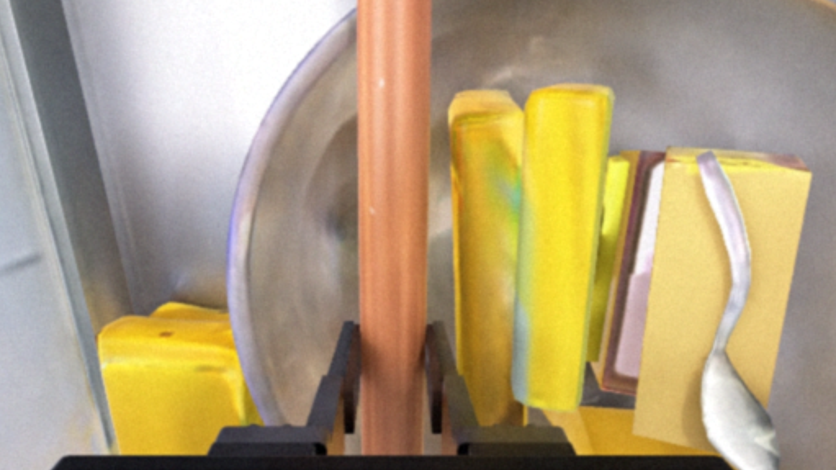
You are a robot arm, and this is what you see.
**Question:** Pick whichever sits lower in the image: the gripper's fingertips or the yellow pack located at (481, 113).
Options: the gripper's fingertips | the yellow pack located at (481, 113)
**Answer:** the gripper's fingertips

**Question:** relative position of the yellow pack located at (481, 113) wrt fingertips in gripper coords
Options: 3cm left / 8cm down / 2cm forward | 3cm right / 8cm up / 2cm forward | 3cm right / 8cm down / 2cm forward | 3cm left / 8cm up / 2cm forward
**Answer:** 3cm right / 8cm up / 2cm forward

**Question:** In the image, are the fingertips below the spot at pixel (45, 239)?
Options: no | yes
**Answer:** yes

